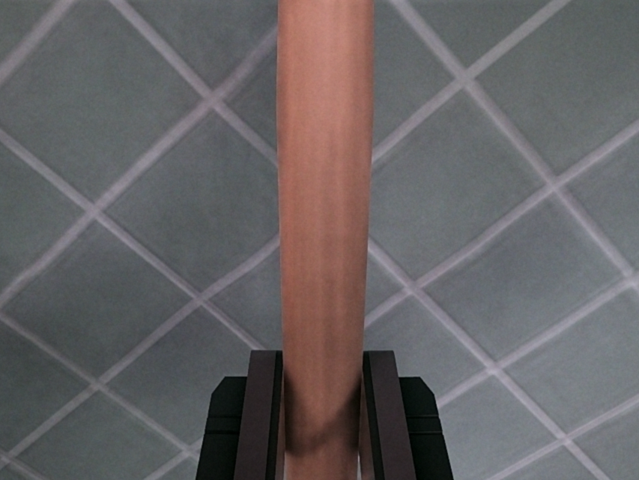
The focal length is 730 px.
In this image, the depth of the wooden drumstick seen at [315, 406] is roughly 13.7 centimetres.
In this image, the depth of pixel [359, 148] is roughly 11.2 centimetres.
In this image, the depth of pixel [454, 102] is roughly 18.3 centimetres.
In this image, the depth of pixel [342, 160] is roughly 11.1 centimetres.
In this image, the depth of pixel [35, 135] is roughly 18.8 centimetres.
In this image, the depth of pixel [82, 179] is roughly 19.4 centimetres.
